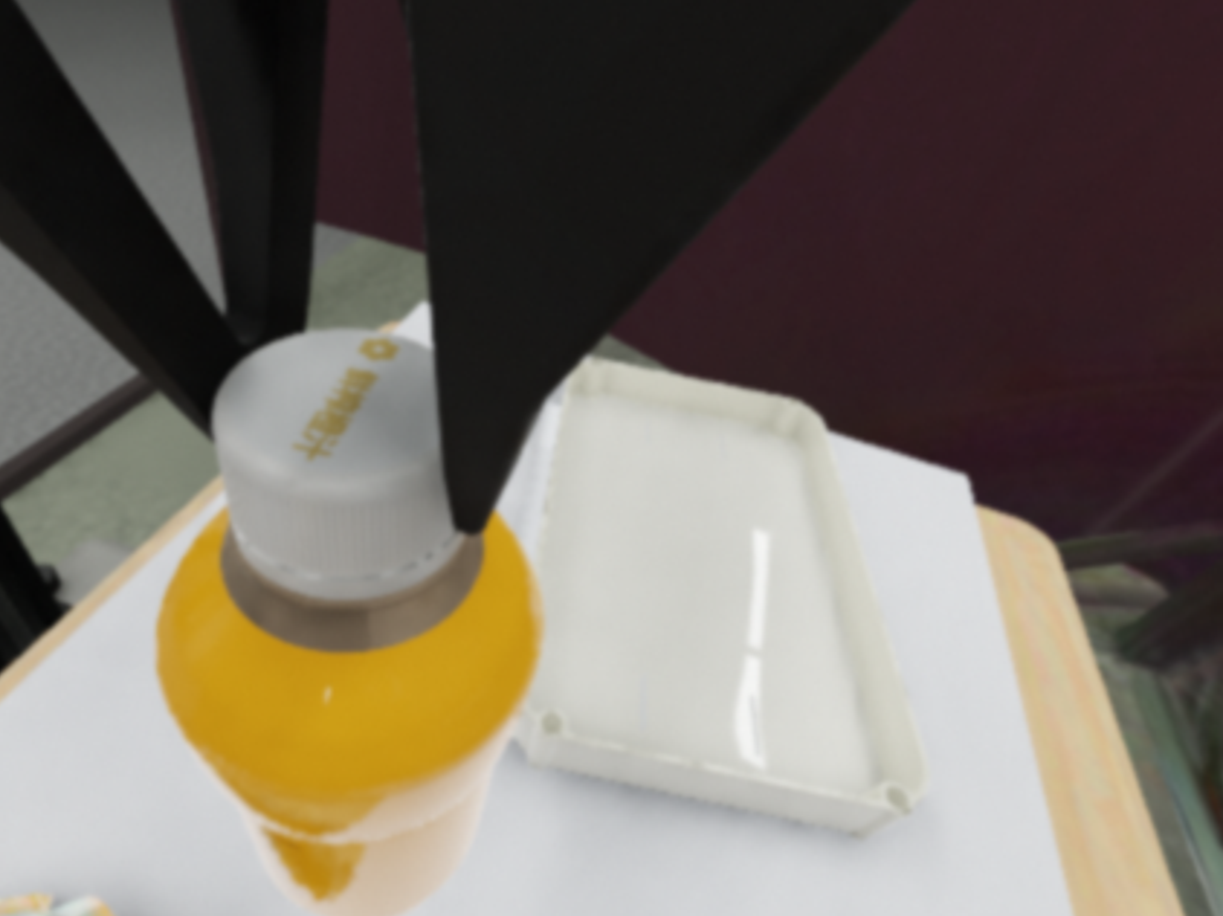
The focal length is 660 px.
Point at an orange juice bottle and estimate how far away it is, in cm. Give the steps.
Pixel: (247, 665)
Edge pixels: (171, 713), (518, 720)
Size in the image = √((518 - 171)² + (720 - 713)²) = 347 px
Real size ≈ 4.7 cm
Distance = focal length · real size / size in the image = 660 · 4.7 / 347 = 8.9 cm
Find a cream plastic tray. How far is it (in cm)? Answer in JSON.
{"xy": [627, 526], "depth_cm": 43.7}
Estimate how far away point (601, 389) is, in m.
0.541
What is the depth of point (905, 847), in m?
0.318
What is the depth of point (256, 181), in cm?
7.6
